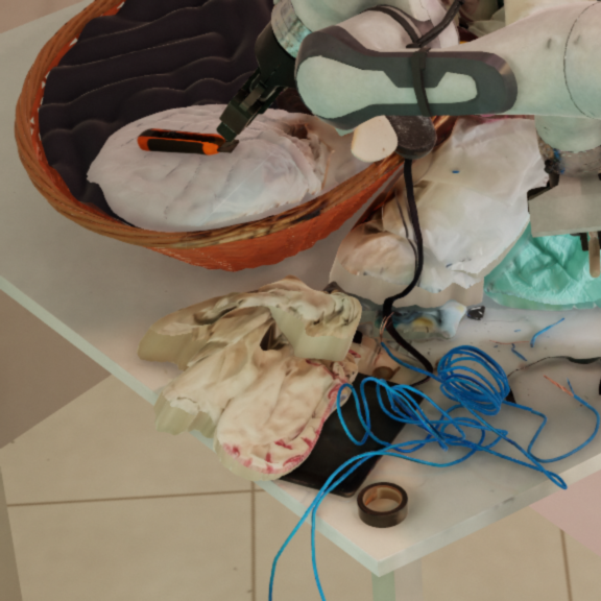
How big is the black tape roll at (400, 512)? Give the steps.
Real span ≈ 5.5 cm
Opposite edges: (356, 505), (407, 505)
Span in the image = 407 − 356 = 51 px
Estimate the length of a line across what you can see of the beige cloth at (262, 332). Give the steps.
Real span ≈ 20.7 cm
Opposite edges: (205, 437), (294, 275)
Span in the image = √((294 − 205)² + (437 − 275)²) = 185 px
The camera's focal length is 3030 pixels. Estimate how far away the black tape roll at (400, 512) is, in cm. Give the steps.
Depth = focal length × real span / span in the image = 3030 × 5.5 / 51 = 326.8 cm
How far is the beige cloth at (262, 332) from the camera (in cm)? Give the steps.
Depth = focal length × real span / span in the image = 3030 × 20.7 / 185 = 339.0 cm
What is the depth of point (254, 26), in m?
3.64
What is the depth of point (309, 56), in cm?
291.3
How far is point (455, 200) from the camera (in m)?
3.47
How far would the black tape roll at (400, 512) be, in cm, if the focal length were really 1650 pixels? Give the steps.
Depth = focal length × real span / span in the image = 1650 × 5.5 / 51 = 177.9 cm
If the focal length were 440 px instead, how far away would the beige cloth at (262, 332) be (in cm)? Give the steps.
Depth = focal length × real span / span in the image = 440 × 20.7 / 185 = 49.2 cm
